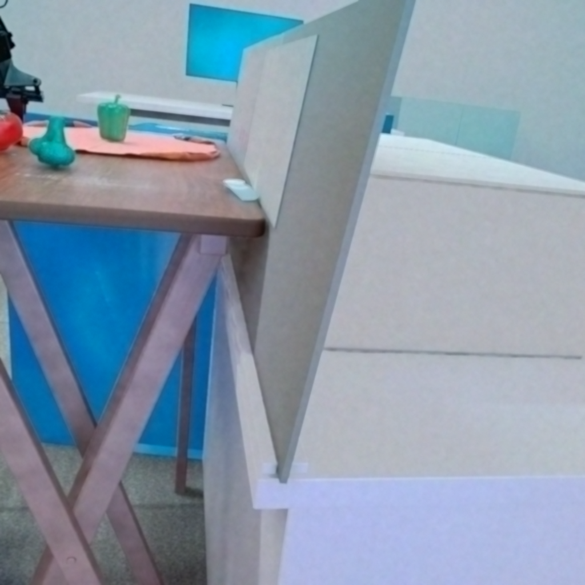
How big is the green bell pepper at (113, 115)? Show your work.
Actual size ≈ 5.9 cm
Edges: (113, 101), (113, 141)
Size in pixels = 141 − 101 = 40 px
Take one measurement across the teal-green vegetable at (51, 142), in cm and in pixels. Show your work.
Actual size ≈ 3.9 cm
Edges: (29, 150), (66, 138)
Size in pixels = √((66 − 29)² + (150 − 138)²) = 39 px
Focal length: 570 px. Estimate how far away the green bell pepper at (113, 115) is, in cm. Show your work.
Distance = focal length × actual size / size in pixels = 570 × 5.9 / 40 = 84.1 cm
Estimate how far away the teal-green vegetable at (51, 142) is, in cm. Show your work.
Distance = focal length × actual size / size in pixels = 570 × 3.9 / 39 = 57.0 cm
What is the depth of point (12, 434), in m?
0.55
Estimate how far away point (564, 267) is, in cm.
54.2
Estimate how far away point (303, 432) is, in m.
0.40
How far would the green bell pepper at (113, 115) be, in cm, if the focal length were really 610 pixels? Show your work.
Distance = focal length × actual size / size in pixels = 610 × 5.9 / 40 = 90.0 cm
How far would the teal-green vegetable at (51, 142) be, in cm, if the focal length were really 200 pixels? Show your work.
Distance = focal length × actual size / size in pixels = 200 × 3.9 / 39 = 20.0 cm
